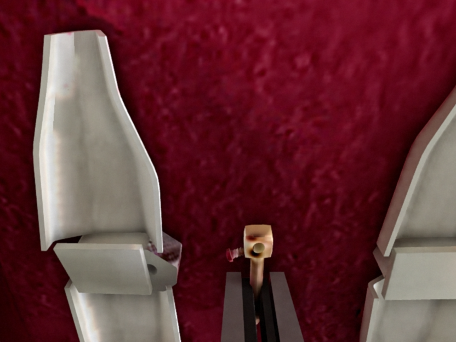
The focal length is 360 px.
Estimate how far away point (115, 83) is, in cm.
7.6
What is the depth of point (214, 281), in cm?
11.7
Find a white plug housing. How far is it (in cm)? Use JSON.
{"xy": [130, 266], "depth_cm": 9.7}
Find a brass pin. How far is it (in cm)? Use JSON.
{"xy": [254, 239], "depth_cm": 8.9}
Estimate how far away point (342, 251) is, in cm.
11.1
